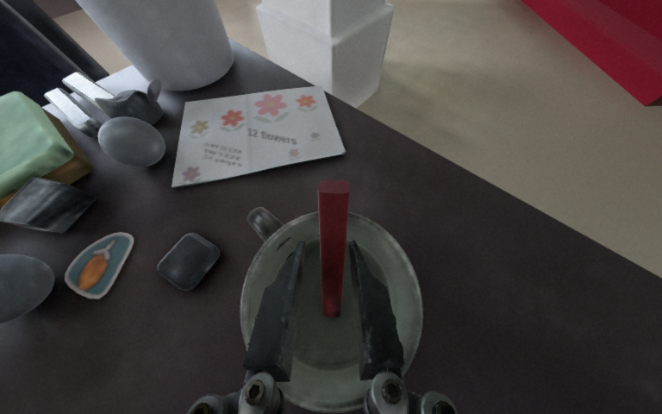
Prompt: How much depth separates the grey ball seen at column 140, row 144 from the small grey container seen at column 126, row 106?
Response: Estimated 3.7 cm.

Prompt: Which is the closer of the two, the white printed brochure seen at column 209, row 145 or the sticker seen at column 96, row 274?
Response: The sticker is closer.

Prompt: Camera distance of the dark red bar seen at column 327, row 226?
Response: I'd estimate 11.1 cm.

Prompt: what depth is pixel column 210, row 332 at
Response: Pixel column 210, row 332 sits about 17.6 cm away.

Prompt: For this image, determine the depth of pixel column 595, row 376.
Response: Roughly 16.3 cm.

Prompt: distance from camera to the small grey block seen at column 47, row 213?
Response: Its depth is about 19.9 cm.

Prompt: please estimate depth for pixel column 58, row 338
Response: It's 17.4 cm away.

